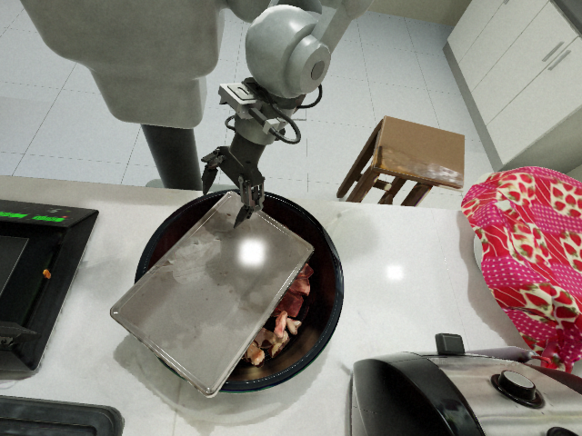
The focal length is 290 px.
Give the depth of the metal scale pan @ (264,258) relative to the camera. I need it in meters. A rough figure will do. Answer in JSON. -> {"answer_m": 0.57}
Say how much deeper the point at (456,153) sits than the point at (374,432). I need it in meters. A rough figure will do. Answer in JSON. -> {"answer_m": 0.73}
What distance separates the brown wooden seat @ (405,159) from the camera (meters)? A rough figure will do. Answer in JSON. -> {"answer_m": 1.11}
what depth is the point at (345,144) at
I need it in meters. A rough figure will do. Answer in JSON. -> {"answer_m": 2.15}
